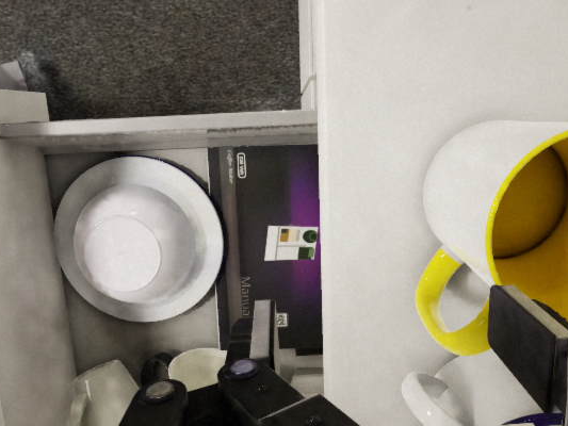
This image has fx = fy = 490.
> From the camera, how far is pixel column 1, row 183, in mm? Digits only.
404
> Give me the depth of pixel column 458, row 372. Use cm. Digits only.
27.9
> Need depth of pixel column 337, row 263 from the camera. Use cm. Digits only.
28.6
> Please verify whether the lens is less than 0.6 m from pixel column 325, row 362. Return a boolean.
True
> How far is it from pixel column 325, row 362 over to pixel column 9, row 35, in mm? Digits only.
1160
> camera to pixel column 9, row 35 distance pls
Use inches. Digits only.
44.2
